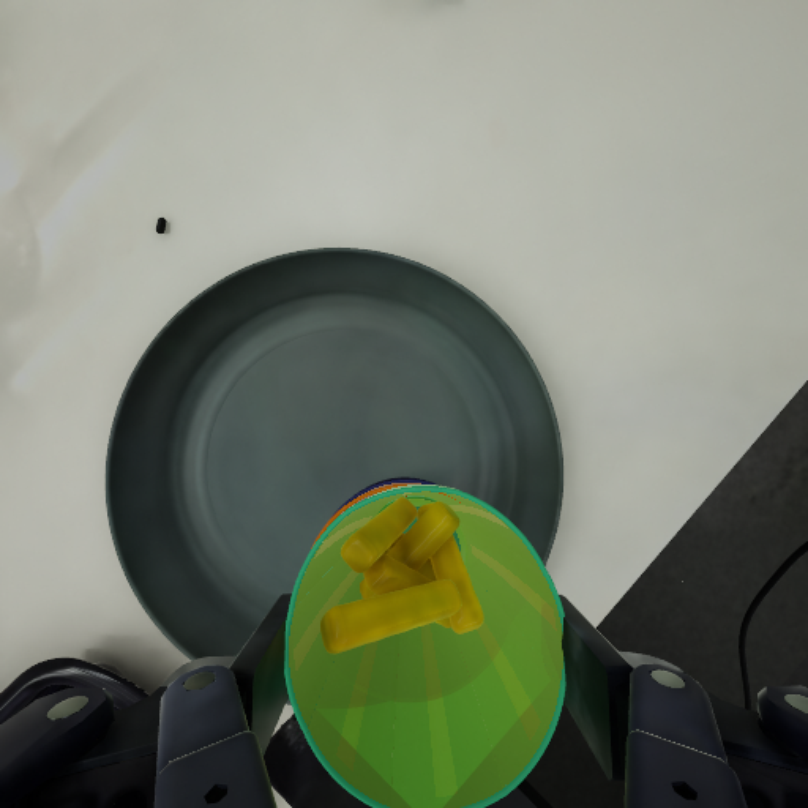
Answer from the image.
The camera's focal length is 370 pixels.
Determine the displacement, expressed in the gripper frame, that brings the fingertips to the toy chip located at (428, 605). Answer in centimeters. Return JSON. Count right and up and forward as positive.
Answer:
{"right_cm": 0.3, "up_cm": 0.1, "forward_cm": 0.6}
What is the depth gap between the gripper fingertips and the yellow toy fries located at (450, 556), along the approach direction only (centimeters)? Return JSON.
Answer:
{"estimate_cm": 2.9}
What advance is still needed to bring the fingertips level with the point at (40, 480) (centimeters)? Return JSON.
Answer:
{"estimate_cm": 11.6}
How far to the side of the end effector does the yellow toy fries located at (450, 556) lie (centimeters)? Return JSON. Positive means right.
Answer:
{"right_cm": 1.3}
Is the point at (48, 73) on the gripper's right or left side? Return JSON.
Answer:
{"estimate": "left"}
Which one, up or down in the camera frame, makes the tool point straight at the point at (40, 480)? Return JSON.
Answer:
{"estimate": "up"}
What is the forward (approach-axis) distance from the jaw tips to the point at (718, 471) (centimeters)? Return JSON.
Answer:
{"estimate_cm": 12.7}
